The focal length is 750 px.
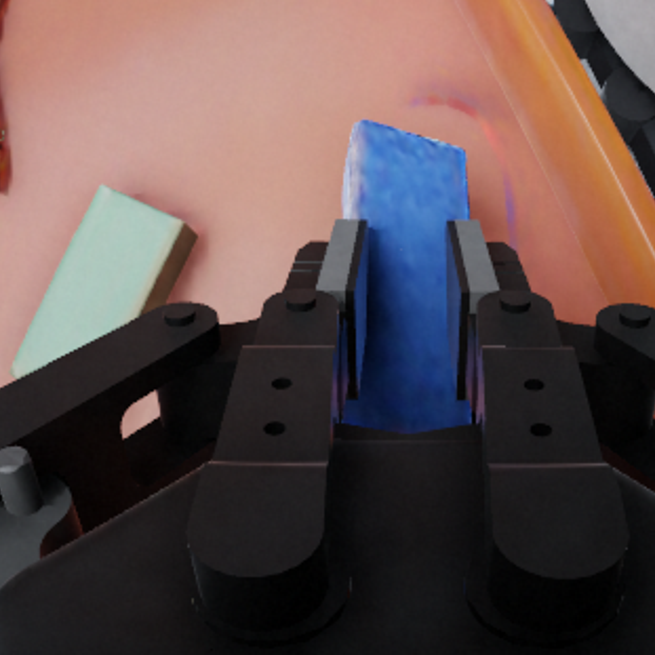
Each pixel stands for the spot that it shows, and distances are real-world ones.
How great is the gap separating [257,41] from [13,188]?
0.301ft

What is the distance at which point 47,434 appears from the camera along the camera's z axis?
0.091m

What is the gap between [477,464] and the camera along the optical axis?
0.275ft

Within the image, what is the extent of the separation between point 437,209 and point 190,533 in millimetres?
109

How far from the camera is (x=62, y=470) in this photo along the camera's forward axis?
0.310ft

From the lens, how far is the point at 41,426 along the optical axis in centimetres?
9.0

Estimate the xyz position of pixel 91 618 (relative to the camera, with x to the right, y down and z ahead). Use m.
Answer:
(-0.022, 0.028, 0.065)

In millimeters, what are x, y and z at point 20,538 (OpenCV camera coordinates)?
(-36, 26, 82)

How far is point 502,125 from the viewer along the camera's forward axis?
206 millimetres

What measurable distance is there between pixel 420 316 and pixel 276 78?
101mm

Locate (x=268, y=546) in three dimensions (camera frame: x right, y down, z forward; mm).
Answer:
(-5, 19, 63)

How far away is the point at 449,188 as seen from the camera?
158mm

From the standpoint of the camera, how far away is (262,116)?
0.705ft

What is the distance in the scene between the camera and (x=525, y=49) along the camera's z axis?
0.651ft

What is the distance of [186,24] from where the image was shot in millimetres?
223
